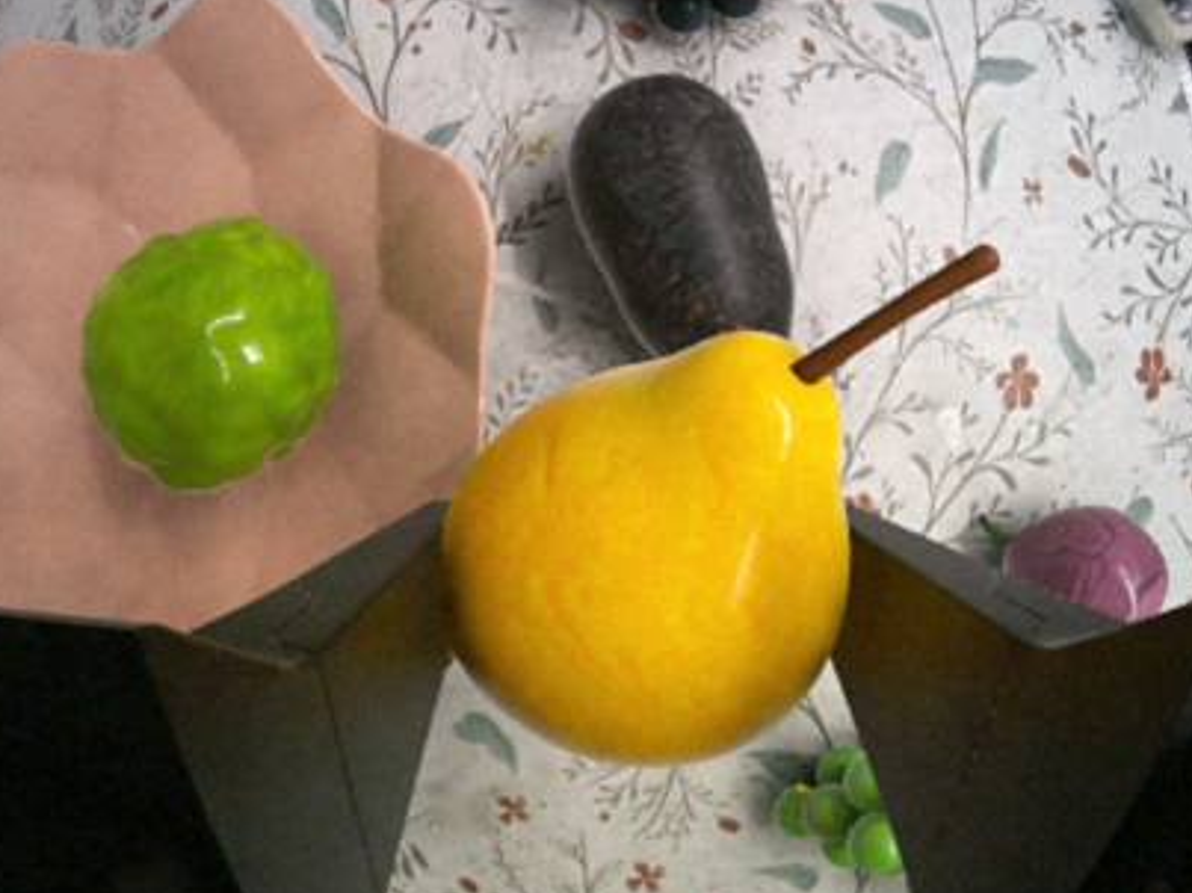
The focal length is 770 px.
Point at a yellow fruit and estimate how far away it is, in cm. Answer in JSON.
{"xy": [593, 560], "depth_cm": 7.8}
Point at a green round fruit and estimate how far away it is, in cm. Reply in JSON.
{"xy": [252, 338], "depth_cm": 17.5}
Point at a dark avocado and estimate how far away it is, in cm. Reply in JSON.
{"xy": [696, 220], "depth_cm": 17.9}
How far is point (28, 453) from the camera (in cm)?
24.1
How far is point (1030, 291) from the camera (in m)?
0.225
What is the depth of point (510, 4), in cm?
23.5
